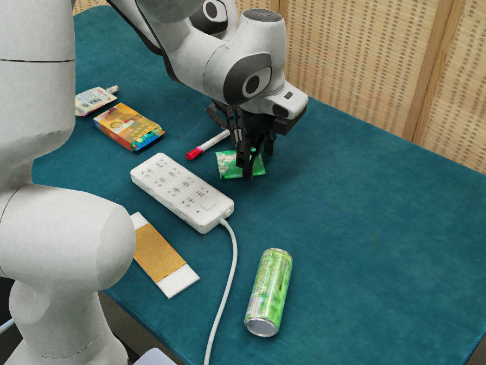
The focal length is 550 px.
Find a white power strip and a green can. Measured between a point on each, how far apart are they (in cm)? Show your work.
White power strip: pixel (191, 197), depth ≈ 108.1 cm
Green can: pixel (261, 325), depth ≈ 87.6 cm
Offset across the image ≈ 23.5 cm
Depth offset = 108.1 − 87.6 = 20.5 cm
Straight-line distance = √(offset across the image² + depth offset²) = √(23.5² + 20.5²) = 31.2 cm
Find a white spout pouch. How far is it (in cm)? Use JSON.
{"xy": [92, 103], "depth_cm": 132.9}
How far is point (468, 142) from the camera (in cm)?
142.0
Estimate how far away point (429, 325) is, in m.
0.894
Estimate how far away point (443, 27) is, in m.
1.331
